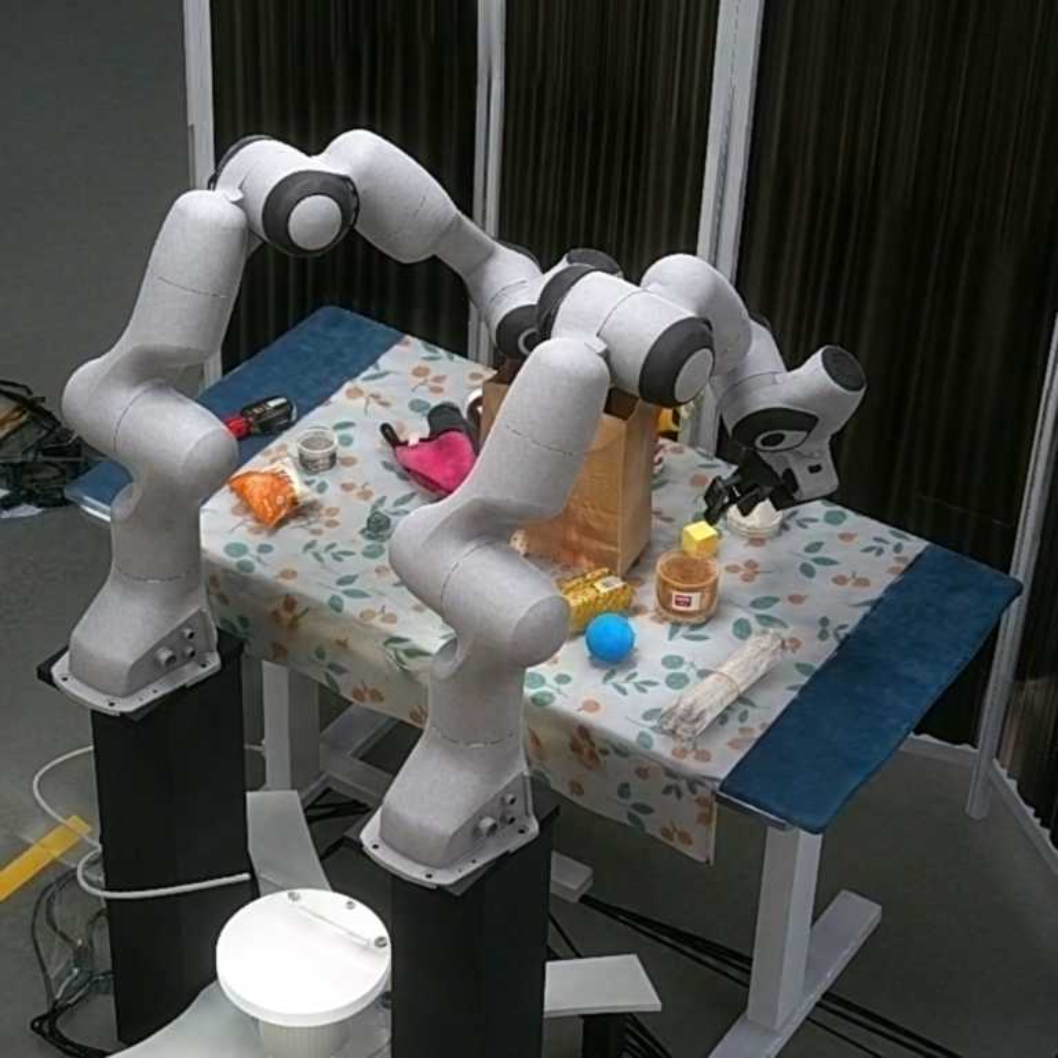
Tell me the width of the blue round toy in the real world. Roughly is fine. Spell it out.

Six centimetres

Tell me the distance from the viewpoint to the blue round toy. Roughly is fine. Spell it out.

Three hundred fifty-four centimetres

